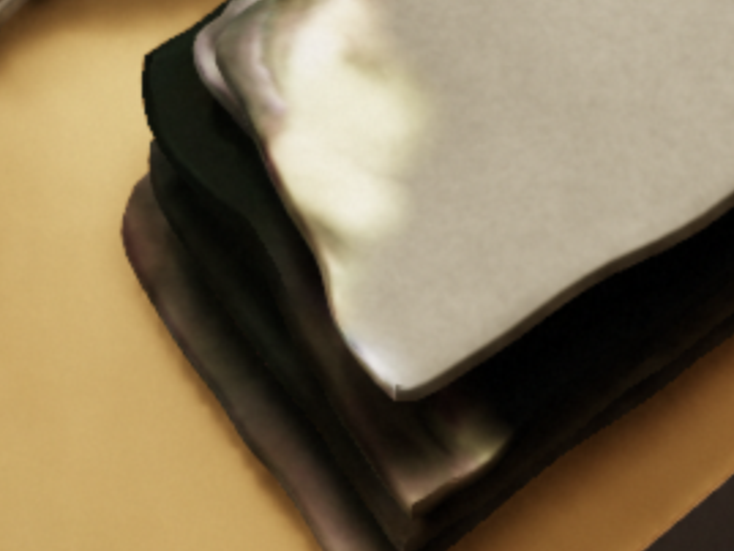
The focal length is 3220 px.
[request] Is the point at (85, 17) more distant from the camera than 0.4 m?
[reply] yes
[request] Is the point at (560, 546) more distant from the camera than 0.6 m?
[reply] yes
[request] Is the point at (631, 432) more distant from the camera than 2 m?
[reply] no
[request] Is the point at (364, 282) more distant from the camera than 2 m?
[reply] no
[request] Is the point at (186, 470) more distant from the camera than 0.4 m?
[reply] yes
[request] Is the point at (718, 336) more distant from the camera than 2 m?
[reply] no
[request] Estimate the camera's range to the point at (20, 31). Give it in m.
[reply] 1.091
